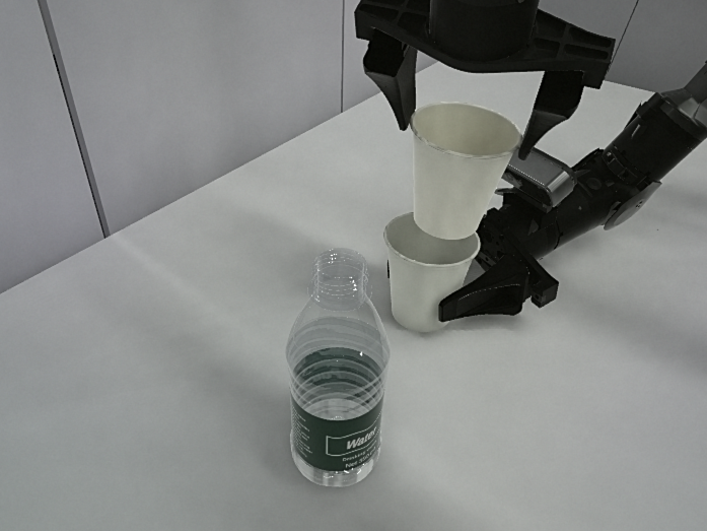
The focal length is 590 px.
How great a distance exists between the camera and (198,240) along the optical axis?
608 millimetres

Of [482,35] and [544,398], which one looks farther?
[544,398]

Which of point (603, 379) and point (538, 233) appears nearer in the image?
point (603, 379)

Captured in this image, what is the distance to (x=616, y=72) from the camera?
1.020 m

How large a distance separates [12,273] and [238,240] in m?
0.211

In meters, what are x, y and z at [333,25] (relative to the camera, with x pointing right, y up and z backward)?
(-0.028, 0.325, -0.808)

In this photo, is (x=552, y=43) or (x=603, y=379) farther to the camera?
(x=603, y=379)

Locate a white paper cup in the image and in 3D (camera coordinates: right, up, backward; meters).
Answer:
[463, 161], at (0.071, 0.067, -0.387)

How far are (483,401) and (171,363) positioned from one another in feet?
0.808

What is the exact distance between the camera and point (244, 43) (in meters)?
0.688

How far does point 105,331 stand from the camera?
50.0cm

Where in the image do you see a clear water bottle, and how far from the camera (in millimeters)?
[345,426], 347 millimeters

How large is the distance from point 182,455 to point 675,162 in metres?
0.481

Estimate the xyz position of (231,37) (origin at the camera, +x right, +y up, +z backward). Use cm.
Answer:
(-13.7, 25.6, -66.8)

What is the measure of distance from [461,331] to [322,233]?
0.629 feet

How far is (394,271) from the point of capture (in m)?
0.480

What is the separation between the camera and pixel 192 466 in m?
0.400

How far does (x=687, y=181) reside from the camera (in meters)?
0.736

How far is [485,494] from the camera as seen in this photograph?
389 millimetres
